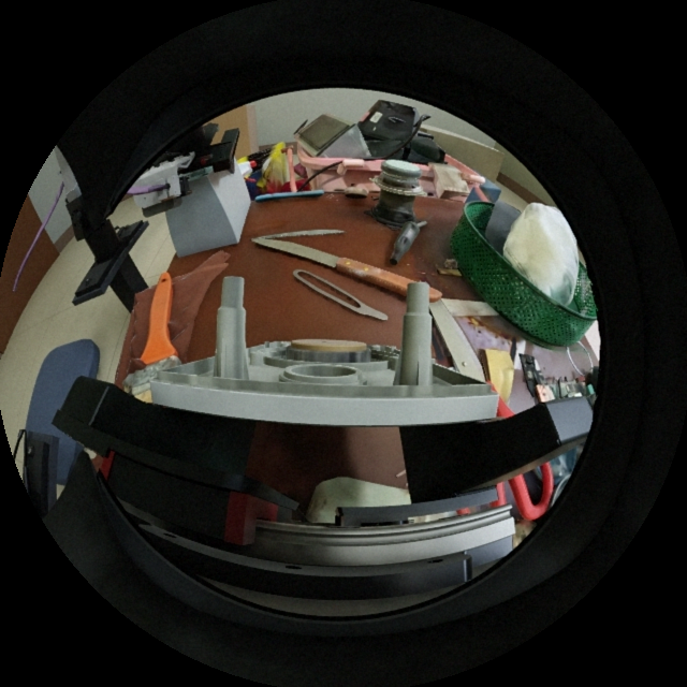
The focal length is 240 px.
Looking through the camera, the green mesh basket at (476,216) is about 34.0 cm away.
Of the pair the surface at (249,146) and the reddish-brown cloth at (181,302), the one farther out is the surface at (249,146).
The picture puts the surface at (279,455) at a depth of 15.8 cm.
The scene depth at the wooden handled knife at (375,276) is 24.9 cm.
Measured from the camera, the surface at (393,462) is 16.0 cm away.
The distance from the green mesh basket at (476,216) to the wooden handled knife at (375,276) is 26.8 cm.
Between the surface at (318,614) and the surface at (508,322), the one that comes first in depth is the surface at (318,614).
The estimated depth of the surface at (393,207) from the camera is 31.9 cm.
